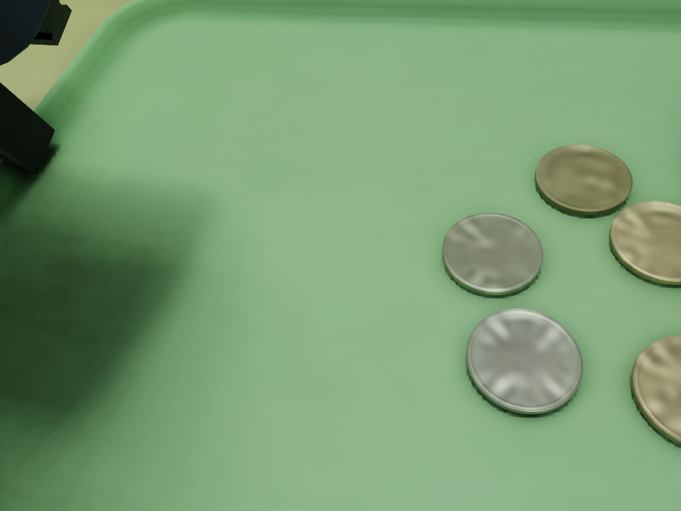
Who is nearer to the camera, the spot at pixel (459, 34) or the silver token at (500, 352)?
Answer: silver token at (500, 352)
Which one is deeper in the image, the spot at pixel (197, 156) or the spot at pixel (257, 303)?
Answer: spot at pixel (197, 156)
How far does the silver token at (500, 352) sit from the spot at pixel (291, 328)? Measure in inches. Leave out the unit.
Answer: 1.9
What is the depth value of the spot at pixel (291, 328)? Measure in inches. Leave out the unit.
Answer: 5.2
